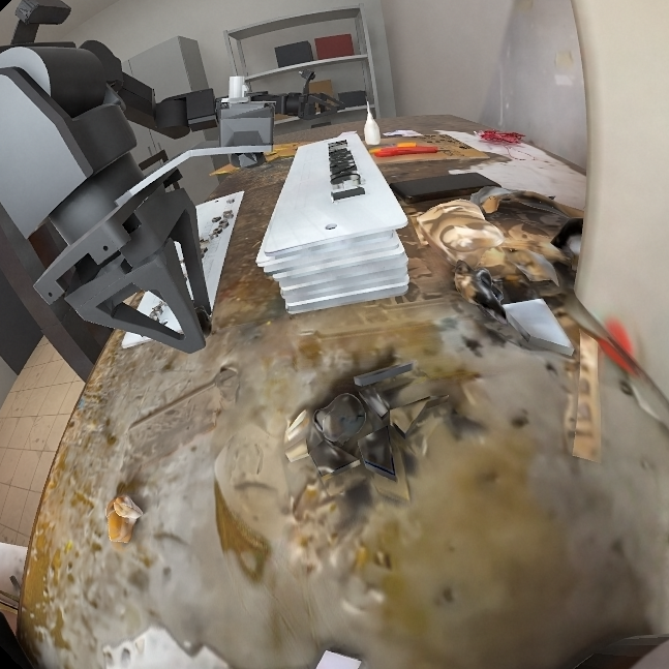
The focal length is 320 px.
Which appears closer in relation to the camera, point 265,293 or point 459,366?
point 459,366

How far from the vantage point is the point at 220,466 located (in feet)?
0.634

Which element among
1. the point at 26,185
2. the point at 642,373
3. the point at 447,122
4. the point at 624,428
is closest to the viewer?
the point at 26,185

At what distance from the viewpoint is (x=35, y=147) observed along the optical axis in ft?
0.252

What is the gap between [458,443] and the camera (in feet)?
0.584

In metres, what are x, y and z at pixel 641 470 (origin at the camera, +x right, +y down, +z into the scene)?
(0.193, 0.088, 0.125)

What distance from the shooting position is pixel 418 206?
423mm

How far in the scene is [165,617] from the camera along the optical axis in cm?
11.9

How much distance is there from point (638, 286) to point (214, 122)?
0.963m

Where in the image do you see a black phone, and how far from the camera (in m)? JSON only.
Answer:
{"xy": [436, 190], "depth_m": 0.426}

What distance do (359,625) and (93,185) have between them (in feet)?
0.799

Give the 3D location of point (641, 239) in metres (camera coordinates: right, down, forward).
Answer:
(0.202, -0.062, 0.138)

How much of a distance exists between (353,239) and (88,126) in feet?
0.663

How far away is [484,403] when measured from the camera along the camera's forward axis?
19.3 cm

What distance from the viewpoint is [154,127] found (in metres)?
0.637

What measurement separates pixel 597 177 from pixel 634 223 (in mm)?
44

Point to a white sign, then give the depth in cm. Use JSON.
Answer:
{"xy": [351, 192], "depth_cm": 29.2}

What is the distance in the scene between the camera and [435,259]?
320mm

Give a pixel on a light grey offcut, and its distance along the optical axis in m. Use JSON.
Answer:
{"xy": [529, 322], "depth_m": 0.223}

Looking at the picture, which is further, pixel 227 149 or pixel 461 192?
pixel 461 192
